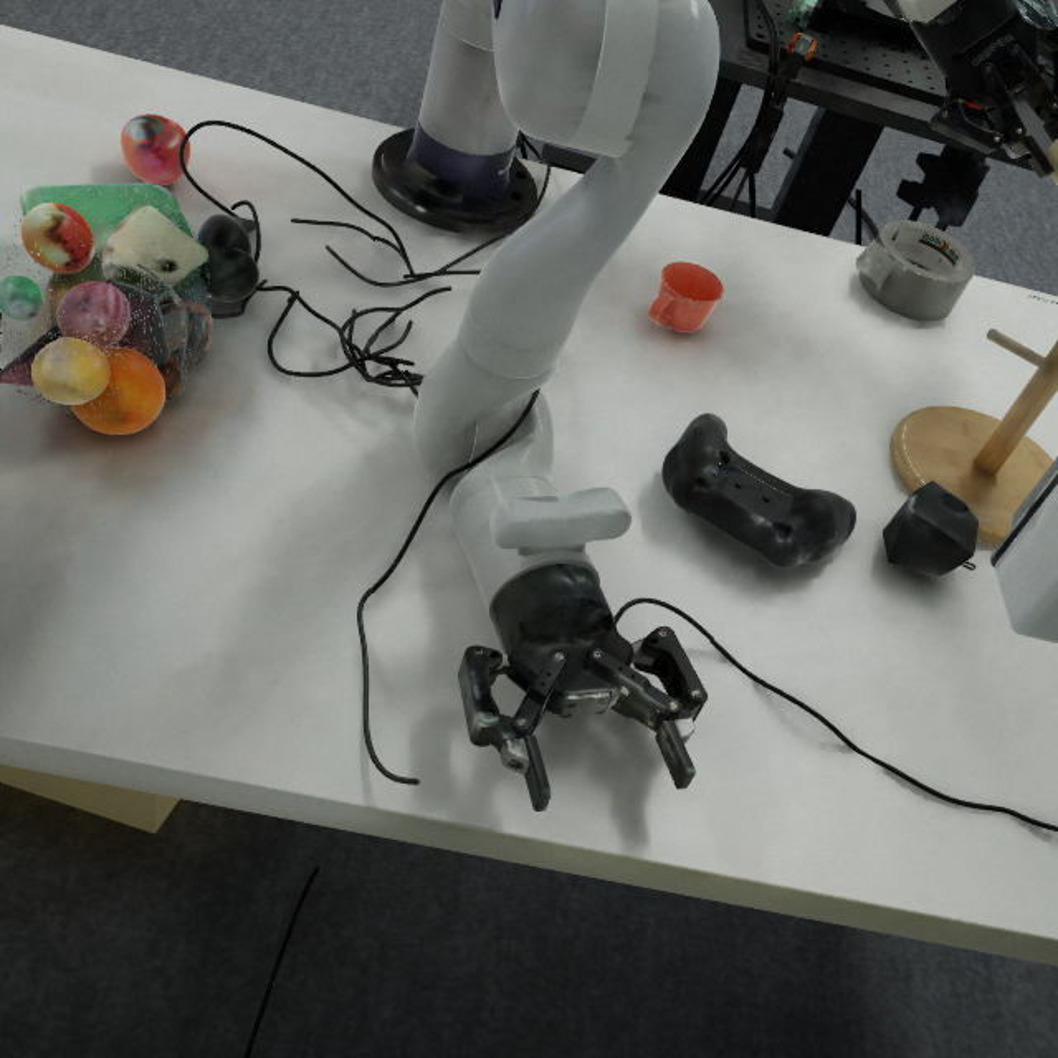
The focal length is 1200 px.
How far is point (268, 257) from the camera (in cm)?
102.3
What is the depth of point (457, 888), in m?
1.47
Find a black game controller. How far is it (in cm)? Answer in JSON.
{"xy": [698, 458], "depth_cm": 89.8}
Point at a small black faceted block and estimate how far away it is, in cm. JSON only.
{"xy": [913, 544], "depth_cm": 91.7}
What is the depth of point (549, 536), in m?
0.75
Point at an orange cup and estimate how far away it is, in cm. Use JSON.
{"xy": [691, 308], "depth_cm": 105.8}
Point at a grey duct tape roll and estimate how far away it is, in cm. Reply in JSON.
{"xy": [919, 255], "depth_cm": 123.8}
